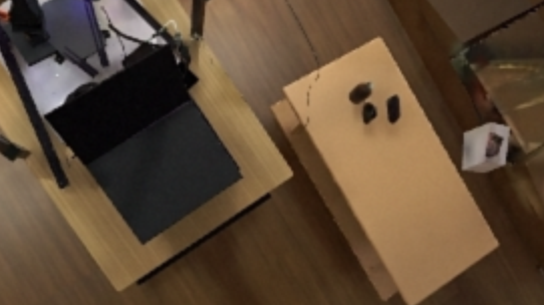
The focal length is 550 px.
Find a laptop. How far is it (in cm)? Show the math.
Position in the image: (135, 155)
Edges: (105, 78), (186, 215)
Apparent span = √((186 − 105)² + (215 − 78)²) = 159 px
Actual span ≈ 46.6 cm
Distance from the camera = focal length × actual span / apparent span = 550 × 46.6 / 159 = 161.2 cm
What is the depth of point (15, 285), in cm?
231.1
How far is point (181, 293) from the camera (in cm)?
248.1
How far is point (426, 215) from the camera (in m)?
2.346
